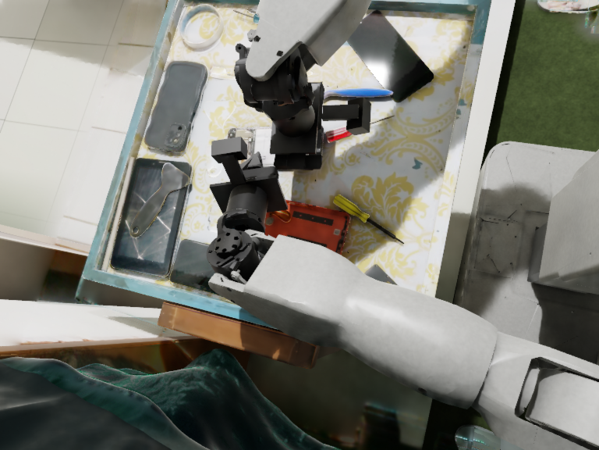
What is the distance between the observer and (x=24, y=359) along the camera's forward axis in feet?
1.523

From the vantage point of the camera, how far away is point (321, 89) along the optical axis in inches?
26.03

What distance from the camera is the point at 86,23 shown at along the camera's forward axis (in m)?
1.549

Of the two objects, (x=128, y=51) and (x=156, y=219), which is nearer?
(x=156, y=219)

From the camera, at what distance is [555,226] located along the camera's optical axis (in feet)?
2.542

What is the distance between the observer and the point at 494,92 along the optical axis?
1170 mm

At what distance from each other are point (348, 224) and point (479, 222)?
0.468 m

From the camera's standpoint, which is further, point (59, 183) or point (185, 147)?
point (59, 183)

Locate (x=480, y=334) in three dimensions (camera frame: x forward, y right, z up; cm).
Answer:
(47.2, 18.8, -11.3)

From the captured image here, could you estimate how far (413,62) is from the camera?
728 mm

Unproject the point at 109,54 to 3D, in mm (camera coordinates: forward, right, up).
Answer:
(1498, -624, 560)

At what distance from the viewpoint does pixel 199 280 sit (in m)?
0.733

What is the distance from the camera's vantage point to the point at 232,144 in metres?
0.605

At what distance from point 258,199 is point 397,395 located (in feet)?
2.233

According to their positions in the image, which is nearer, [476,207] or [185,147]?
[185,147]

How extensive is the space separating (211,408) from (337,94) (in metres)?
0.503

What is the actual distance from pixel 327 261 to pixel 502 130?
0.976m
